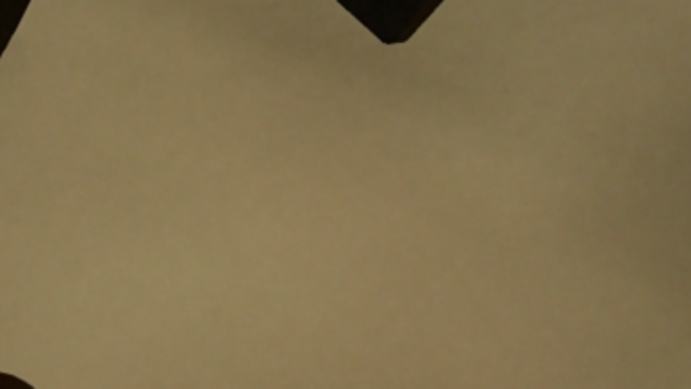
What's the range from the camera to the spot at pixel (488, 25)? -> 0.582m
What's the z-distance of the spot at pixel (661, 375) from the camera? -> 0.492m
For this image, is the spot at pixel (582, 50) less than 0.35m away from the camera? (yes/no) -> No
How long would a straight line from the spot at pixel (54, 173) to the spot at pixel (582, 50) be? -> 0.121m
Can you tell how far the spot at pixel (143, 380) is from the camera? -> 0.477m
I need to know: is the spot at pixel (313, 33) over 1m from the camera? (yes/no) -> No
Measure the straight-line distance from the spot at pixel (313, 33) to the spot at pixel (661, 375). -> 0.122m
Let me know the depth of the spot at pixel (54, 173). -> 0.524m
